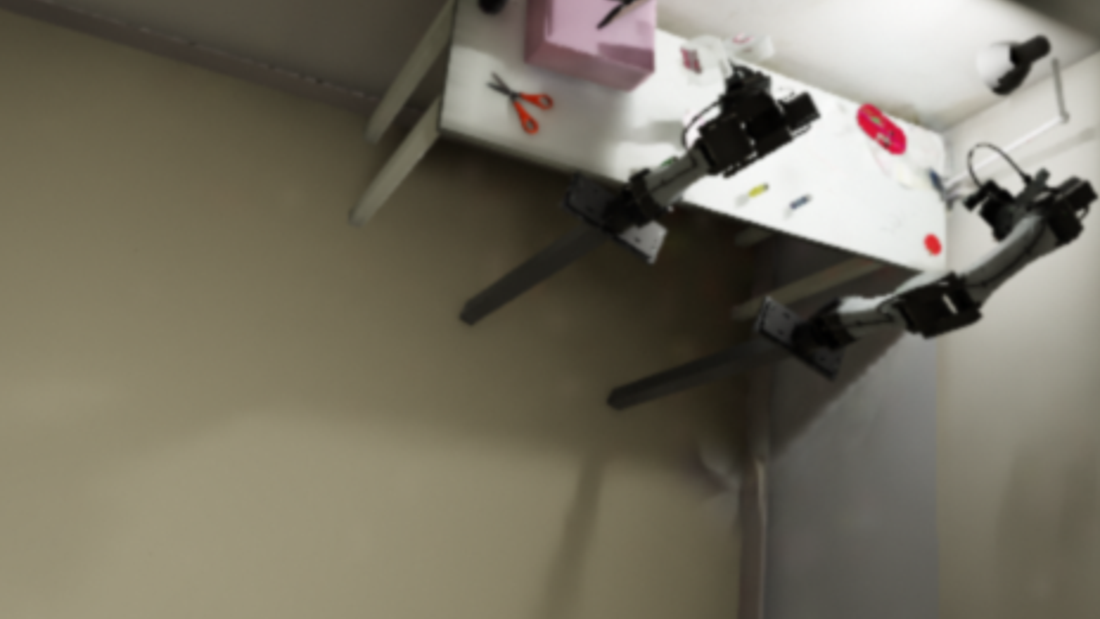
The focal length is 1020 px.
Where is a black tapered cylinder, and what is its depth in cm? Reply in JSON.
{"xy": [494, 1], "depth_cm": 186.3}
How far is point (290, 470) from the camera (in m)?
2.331
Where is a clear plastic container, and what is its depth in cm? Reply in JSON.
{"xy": [705, 69], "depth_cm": 188.2}
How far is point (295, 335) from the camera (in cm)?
240.4
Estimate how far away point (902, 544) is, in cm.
229.5
